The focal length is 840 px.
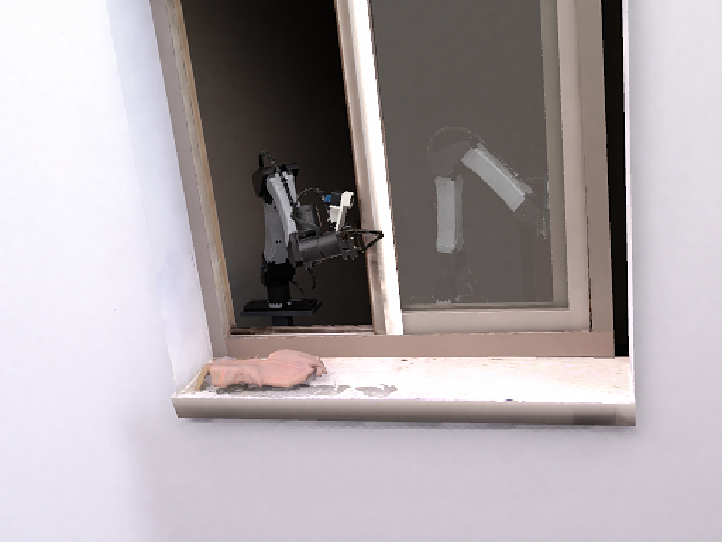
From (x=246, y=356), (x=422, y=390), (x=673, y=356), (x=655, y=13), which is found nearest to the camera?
(x=655, y=13)

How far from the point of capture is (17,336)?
1925 millimetres

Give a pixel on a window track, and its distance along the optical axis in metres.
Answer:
(416,345), 1.867 metres

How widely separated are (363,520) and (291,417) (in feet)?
0.939

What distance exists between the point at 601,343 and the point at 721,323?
0.285m

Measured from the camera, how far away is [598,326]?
1.753 m

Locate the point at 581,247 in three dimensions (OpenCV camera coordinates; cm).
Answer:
(45.1, -4.8, 172.4)

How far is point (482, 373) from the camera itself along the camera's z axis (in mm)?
1766

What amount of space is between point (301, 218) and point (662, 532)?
995 mm

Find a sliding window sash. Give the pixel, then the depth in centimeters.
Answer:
(490,235), 177.2 centimeters

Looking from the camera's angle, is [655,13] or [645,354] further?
[645,354]

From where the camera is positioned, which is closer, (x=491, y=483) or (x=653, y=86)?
(x=653, y=86)

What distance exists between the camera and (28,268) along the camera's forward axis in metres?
1.861

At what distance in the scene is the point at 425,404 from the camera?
5.544 ft

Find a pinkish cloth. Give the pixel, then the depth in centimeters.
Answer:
(258, 371), 180.2 centimeters

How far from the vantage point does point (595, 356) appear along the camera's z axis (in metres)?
1.774

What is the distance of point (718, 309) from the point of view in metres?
1.519

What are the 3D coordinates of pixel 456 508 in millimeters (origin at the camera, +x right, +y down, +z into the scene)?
(201, 501, 1776)

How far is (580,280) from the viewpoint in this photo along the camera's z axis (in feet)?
5.723

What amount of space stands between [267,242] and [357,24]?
710 millimetres
